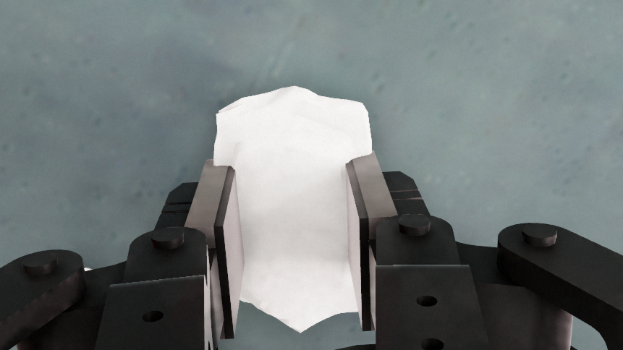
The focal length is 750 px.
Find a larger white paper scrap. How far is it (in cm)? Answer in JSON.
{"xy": [310, 131], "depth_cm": 15.0}
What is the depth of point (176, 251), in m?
0.115
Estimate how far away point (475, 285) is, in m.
0.112
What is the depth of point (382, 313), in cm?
8.6
